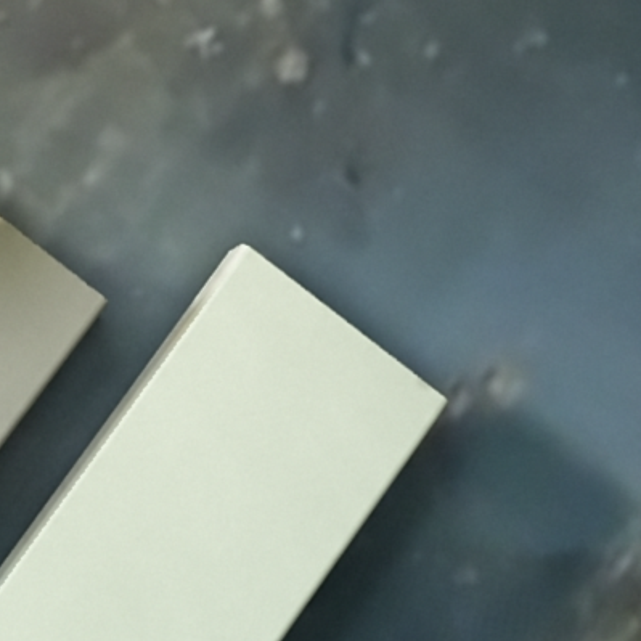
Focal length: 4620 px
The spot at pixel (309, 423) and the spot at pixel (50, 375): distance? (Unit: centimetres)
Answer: 4.8 cm
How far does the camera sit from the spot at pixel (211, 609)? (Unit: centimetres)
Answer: 81.8 cm
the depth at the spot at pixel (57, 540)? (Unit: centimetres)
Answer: 81.3 cm
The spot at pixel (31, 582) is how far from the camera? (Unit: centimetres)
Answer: 81.1 cm
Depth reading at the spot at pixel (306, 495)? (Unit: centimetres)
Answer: 82.6 cm
